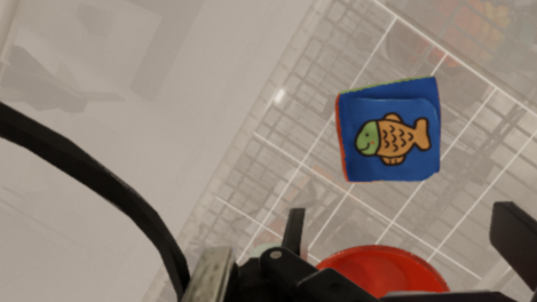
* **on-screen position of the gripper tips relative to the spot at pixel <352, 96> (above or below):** Below.
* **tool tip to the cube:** 0.091 meters.
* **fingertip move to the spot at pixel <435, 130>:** Right: 0.045 meters, up: 0.023 meters and forward: 0.087 meters.
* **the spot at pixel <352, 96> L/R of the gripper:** Left.
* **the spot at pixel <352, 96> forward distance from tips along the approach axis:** 0.108 meters.
